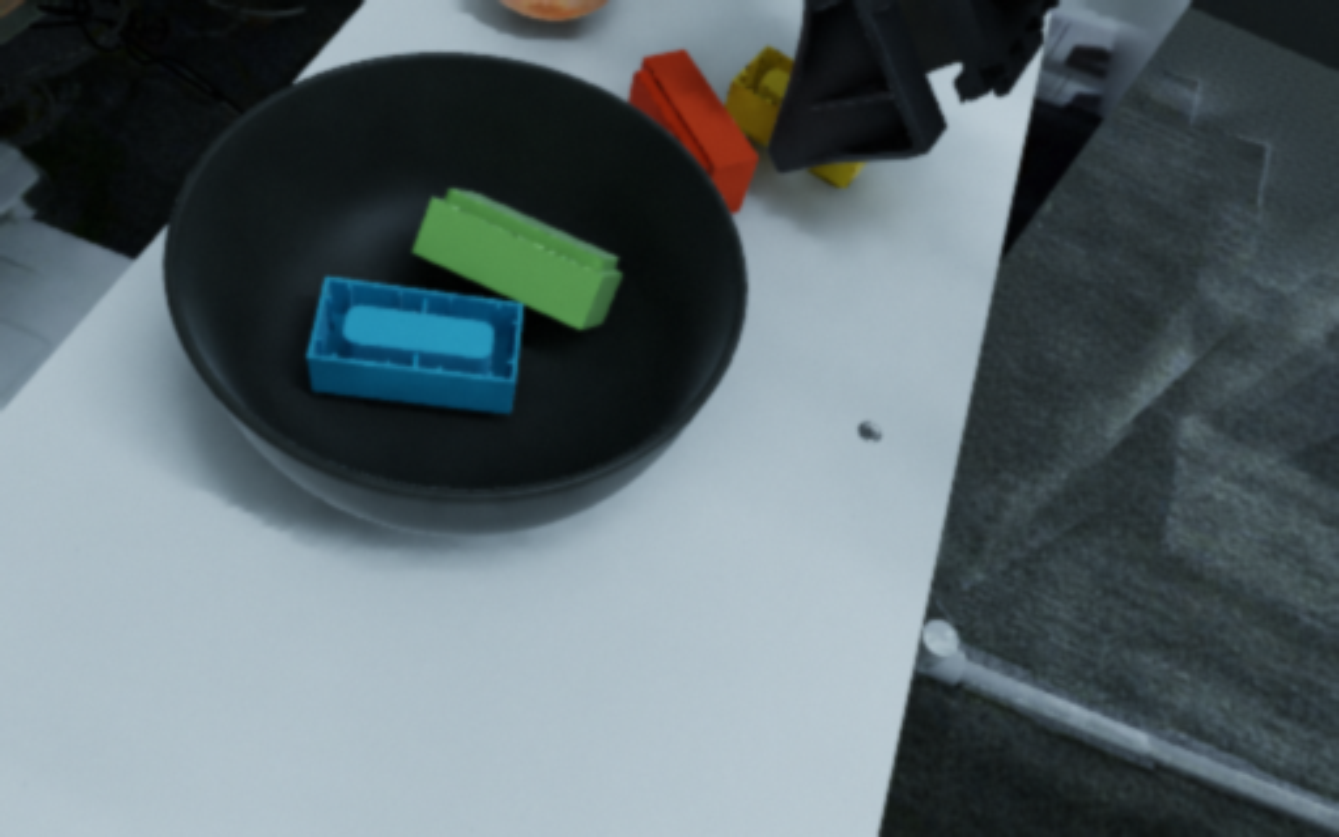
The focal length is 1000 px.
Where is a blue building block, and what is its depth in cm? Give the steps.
Position in the image: (448, 338)
Opposite edges: (311, 332), (517, 360)
Apparent size = √((517 − 311)² + (360 − 332)²) = 208 px
Actual size ≈ 6.7 cm
Depth = focal length × actual size ÷ apparent size = 1000 × 6.7 ÷ 208 = 32.2 cm
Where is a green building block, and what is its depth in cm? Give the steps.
Position in the image: (547, 262)
Opposite edges: (424, 214), (611, 299)
Apparent size = √((611 − 424)² + (299 − 214)²) = 205 px
Actual size ≈ 6.8 cm
Depth = focal length × actual size ÷ apparent size = 1000 × 6.8 ÷ 205 = 33.2 cm
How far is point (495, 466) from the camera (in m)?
0.326
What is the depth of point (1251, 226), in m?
1.586
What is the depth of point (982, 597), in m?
1.153
